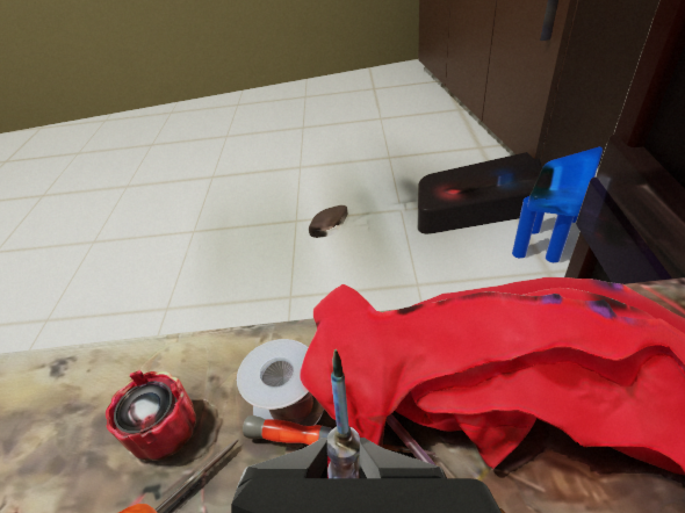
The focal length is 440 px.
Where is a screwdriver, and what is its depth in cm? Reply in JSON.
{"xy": [251, 423], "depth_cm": 29.1}
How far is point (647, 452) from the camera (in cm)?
24.7
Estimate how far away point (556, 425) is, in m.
0.24
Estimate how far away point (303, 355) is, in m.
0.29
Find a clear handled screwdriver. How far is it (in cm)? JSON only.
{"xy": [340, 447], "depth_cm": 18.5}
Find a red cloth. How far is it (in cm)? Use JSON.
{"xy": [678, 382], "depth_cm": 24.2}
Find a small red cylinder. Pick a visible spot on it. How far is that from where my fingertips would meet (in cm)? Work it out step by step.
Where the fingertips would meet: at (343, 451), depth ~ 20.0 cm
Small red cylinder: at (154, 405), depth ~ 28.4 cm
Ahead = object depth - fingertip depth = 28.4 - 20.0 = 8.4 cm
Right of the fingertips ~ -12.2 cm
Down from the fingertips ~ 0.3 cm
Distance = sqrt(ahead**2 + right**2 + down**2) = sqrt(8.4**2 + (-12.2)**2 + 0.3**2) = 14.8 cm
